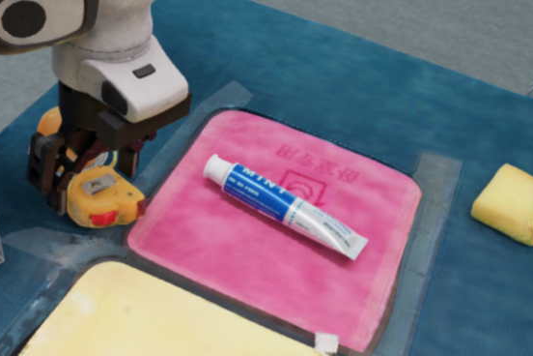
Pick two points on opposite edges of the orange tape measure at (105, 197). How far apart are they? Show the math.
Real size ≈ 7.0 cm
Endpoints: (73, 219), (128, 182)
Size in the image = √((128 - 73)² + (219 - 182)²) = 66 px
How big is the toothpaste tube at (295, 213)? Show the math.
Real size ≈ 17.2 cm
Endpoints: (225, 173), (361, 251)
Size in the image = √((361 - 225)² + (251 - 173)²) = 157 px
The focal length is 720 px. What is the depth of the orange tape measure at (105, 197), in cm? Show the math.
Depth = focal length · real size / size in the image = 720 · 7.0 / 66 = 76.4 cm
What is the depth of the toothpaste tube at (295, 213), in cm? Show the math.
Depth = focal length · real size / size in the image = 720 · 17.2 / 157 = 78.9 cm
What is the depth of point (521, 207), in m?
0.85
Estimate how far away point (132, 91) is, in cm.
61.0
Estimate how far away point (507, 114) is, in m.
1.05
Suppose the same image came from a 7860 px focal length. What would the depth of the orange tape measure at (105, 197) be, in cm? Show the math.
Depth = focal length · real size / size in the image = 7860 · 7.0 / 66 = 833.6 cm
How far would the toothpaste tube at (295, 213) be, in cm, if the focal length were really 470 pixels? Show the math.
Depth = focal length · real size / size in the image = 470 · 17.2 / 157 = 51.5 cm
